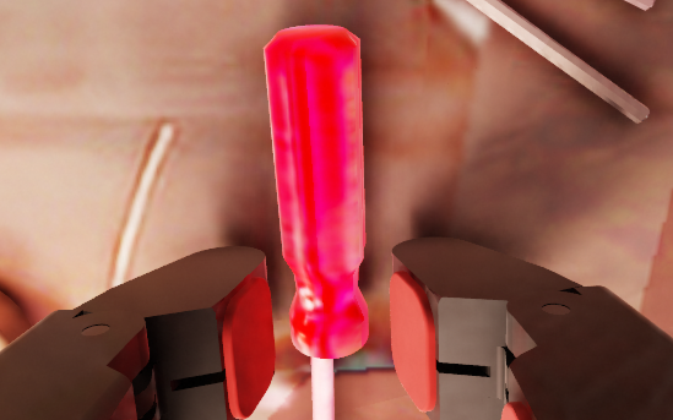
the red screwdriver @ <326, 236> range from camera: 170 millimeters
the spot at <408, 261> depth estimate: 179 millimeters
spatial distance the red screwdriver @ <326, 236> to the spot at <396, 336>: 37 millimeters
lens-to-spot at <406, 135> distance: 190 millimeters
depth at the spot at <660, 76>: 183 millimeters
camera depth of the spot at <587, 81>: 177 millimeters
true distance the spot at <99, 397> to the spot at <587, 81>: 146 millimeters
